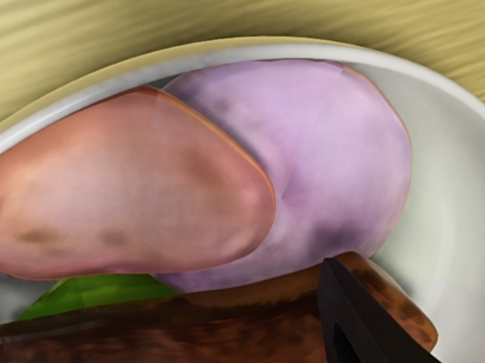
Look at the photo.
Input: Teleop check — nudging the hand 0.4 in forward, would it still be short of the spot at pixel (396, 186)? Yes or no?
Output: Yes.
Input: How far ahead along the tool axis is the spot at pixel (408, 102) from the TCP, in inches?
Output: 1.3 in.
Input: How far apart sideways are the gripper tips and the spot at pixel (396, 186), and in what direction, in inches?
Output: Right 2.8 in.
Input: Which direction and how far sideways to align the fingertips with the spot at pixel (408, 102), in inches?
Output: Right 2.8 in.
